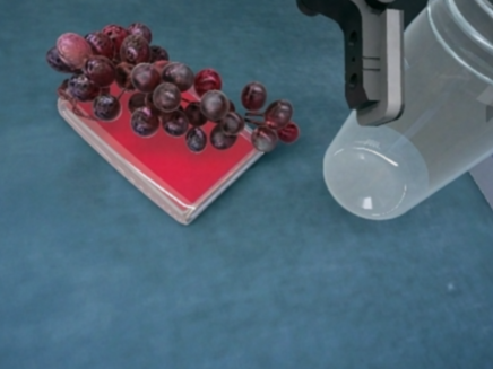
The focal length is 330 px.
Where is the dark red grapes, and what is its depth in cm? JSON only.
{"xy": [141, 73], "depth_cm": 18.1}
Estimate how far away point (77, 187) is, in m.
0.212
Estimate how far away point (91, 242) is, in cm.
19.8
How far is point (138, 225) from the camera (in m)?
0.207
